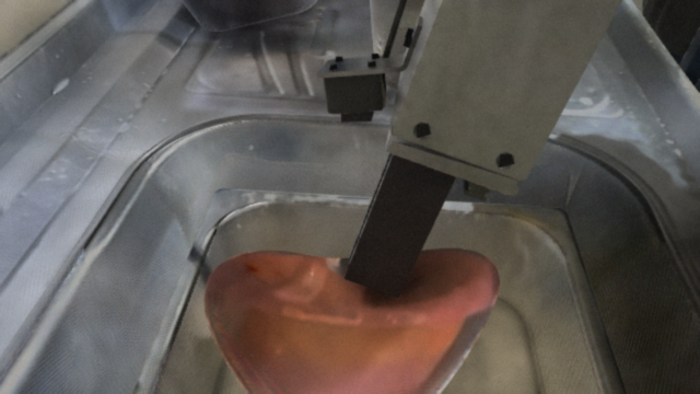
Q: Find the depth of the spot at (123,232). Give it in inches.
A: About 14.1 inches
Q: What's the camera's distance to the spot at (470,38) (inches)?
A: About 5.8 inches
Q: Please determine how far apart the spot at (470,38) and the spot at (575,354) are. Give it in inches.
A: About 9.7 inches
